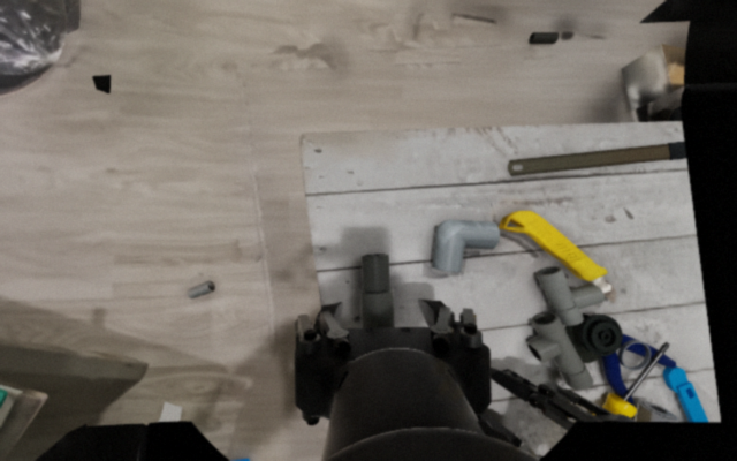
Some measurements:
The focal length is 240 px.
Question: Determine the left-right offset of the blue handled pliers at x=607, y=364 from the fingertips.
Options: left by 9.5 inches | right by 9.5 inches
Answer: right by 9.5 inches

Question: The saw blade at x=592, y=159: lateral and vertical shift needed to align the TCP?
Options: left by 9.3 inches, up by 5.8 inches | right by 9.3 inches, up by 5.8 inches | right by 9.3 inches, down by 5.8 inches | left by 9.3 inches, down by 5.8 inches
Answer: right by 9.3 inches, up by 5.8 inches

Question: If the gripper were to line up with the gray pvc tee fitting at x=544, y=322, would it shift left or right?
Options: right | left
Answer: right

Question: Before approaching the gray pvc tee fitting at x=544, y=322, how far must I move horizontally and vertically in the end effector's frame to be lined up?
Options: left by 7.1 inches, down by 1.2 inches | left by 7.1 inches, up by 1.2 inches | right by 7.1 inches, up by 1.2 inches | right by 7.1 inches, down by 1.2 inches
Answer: right by 7.1 inches, down by 1.2 inches

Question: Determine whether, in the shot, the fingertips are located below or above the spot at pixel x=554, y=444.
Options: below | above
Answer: above

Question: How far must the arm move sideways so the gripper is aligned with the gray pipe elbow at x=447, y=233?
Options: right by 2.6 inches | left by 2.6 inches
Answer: right by 2.6 inches

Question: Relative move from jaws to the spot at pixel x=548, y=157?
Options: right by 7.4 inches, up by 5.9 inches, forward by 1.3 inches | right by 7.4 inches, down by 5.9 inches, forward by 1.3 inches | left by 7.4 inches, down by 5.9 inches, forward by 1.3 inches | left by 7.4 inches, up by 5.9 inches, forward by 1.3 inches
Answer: right by 7.4 inches, up by 5.9 inches, forward by 1.3 inches

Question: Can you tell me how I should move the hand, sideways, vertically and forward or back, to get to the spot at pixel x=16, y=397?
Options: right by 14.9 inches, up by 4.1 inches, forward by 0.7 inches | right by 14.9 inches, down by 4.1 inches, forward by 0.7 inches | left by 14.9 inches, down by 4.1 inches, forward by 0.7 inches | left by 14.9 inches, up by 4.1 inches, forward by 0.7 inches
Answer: left by 14.9 inches, down by 4.1 inches, forward by 0.7 inches

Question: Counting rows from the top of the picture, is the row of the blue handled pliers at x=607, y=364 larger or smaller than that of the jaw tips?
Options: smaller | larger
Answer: larger

